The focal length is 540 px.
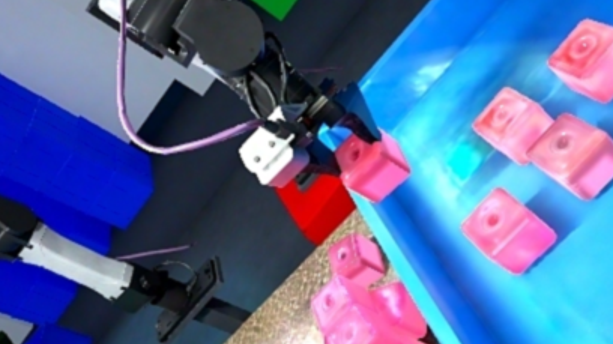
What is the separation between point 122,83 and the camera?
1.561ft

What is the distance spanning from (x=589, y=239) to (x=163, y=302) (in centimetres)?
79.8

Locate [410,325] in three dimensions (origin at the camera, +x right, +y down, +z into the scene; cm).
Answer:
(12.0, 17.6, 62.2)

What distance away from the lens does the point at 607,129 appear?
549mm

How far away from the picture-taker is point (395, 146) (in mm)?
582

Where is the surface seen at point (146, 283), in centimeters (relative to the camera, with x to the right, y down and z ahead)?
(-30.4, 21.1, 100.6)

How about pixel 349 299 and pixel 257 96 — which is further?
pixel 349 299

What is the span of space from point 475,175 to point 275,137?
30.5 cm

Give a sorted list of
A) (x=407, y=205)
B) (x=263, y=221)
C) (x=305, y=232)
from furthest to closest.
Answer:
(x=263, y=221) → (x=305, y=232) → (x=407, y=205)

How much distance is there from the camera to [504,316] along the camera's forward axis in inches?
21.15

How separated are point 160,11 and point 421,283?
0.36 metres

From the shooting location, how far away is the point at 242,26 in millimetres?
429

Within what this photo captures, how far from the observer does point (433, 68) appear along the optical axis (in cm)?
77.7

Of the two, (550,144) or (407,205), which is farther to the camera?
(407,205)

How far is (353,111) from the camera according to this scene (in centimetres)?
50.0

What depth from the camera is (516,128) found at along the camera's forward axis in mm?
568

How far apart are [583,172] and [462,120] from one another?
8.85 inches

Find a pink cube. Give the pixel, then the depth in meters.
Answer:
(385, 164), 0.547 meters
